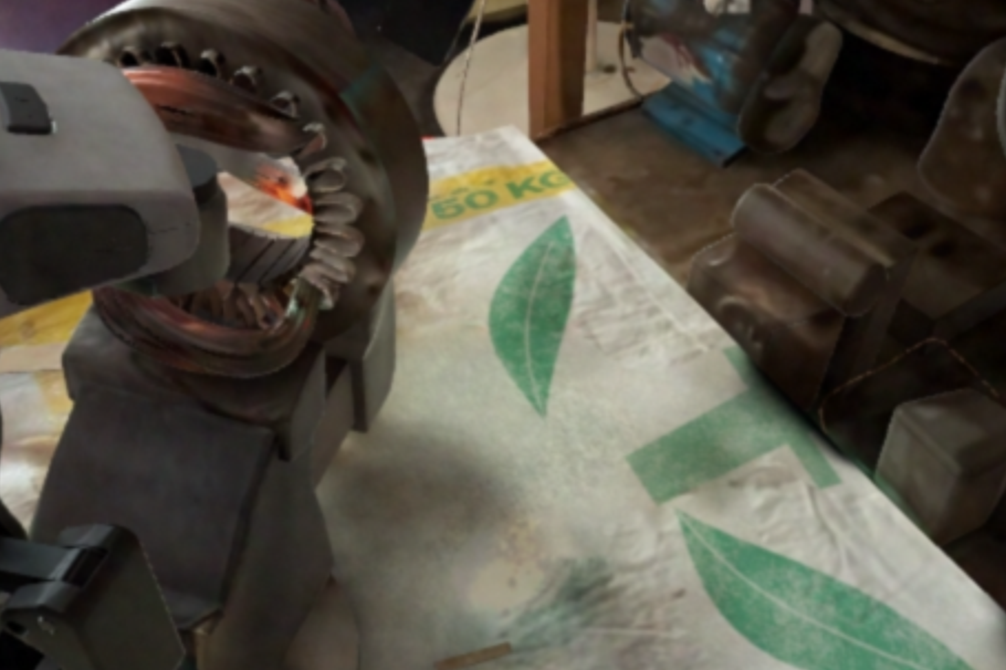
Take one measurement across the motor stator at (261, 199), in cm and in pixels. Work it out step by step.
Actual size ≈ 14.7 cm
Edges: (88, 23), (370, 309)
Size in the image = sqrt((370 - 88)^2 + (309 - 23)^2) = 402 px
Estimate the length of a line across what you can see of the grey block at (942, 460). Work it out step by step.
Actual size ≈ 8.2 cm
Edges: (886, 433), (1003, 491)
Size in the image = sqrt((1003 - 886)^2 + (491 - 433)^2) = 131 px
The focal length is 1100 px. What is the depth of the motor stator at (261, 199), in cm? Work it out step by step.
Depth = focal length * actual size / size in the image = 1100 * 14.7 / 402 = 40.2 cm
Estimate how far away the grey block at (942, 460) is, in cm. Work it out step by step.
Depth = focal length * actual size / size in the image = 1100 * 8.2 / 131 = 68.9 cm
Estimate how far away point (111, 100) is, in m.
0.258
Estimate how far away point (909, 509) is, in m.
0.709
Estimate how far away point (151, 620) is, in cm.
29.0
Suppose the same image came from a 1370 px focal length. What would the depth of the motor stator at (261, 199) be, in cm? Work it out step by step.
Depth = focal length * actual size / size in the image = 1370 * 14.7 / 402 = 50.1 cm
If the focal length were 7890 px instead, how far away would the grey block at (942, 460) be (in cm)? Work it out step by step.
Depth = focal length * actual size / size in the image = 7890 * 8.2 / 131 = 493.9 cm
